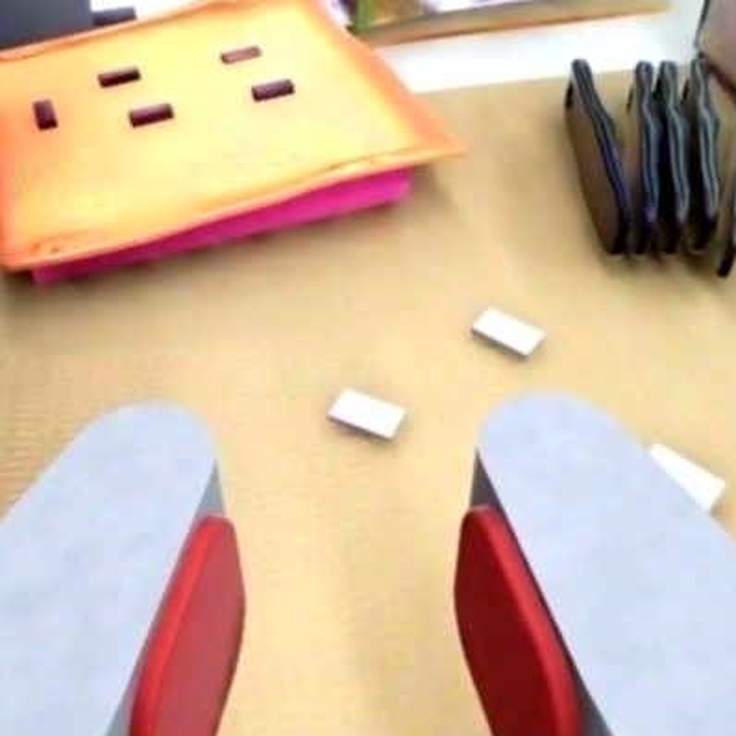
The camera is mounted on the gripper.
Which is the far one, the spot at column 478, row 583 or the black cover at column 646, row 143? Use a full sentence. Comparing the spot at column 478, row 583 with the black cover at column 646, row 143, the object at greater depth is the black cover at column 646, row 143.
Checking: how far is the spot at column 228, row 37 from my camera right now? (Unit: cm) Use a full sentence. Along the camera's viewing axis, the spot at column 228, row 37 is 35.0 cm out.
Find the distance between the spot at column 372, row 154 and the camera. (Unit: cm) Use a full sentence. The z-distance from the camera to the spot at column 372, row 154 is 28.7 cm.
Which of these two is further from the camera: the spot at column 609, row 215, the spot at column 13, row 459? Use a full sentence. Looking at the spot at column 609, row 215 and the spot at column 13, row 459, the one further back is the spot at column 609, row 215.
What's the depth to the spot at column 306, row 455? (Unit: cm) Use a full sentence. From where the picture was taken, the spot at column 306, row 455 is about 22.9 cm away.
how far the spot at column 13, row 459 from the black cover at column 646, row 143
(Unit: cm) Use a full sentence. Taking depth into account, the spot at column 13, row 459 and the black cover at column 646, row 143 are 21.2 cm apart.
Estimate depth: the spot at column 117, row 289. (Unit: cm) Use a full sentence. The spot at column 117, row 289 is at a depth of 27.2 cm.
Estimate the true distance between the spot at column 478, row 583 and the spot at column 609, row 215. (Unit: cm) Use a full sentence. The distance separating the spot at column 478, row 583 and the spot at column 609, row 215 is roughly 18.7 cm.
